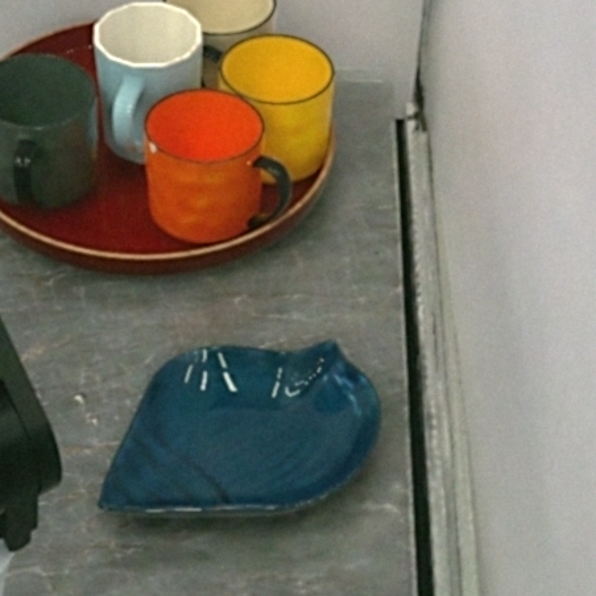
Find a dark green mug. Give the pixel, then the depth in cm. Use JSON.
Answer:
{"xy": [46, 160], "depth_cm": 134.7}

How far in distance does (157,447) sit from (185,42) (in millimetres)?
360

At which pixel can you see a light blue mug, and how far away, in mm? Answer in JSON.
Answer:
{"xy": [136, 41], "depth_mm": 1420}

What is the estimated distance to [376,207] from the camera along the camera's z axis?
1418 millimetres

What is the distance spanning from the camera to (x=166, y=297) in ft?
4.382

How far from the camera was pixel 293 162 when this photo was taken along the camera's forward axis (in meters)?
1.403

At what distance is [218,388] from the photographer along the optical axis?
1253 mm

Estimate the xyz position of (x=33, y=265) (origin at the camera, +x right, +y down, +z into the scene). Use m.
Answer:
(-0.200, -0.024, 1.355)

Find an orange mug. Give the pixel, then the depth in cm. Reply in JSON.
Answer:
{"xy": [205, 152], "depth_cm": 140.6}

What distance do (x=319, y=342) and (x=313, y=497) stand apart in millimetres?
176

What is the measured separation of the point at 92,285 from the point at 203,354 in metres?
0.132

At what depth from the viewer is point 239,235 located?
137.7 cm

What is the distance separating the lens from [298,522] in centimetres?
118.4

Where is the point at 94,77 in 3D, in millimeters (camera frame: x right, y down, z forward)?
(-170, -184, 1512)

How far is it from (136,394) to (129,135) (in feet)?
0.676

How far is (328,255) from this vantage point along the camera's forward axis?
1376 millimetres

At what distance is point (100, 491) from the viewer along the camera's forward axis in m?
1.157
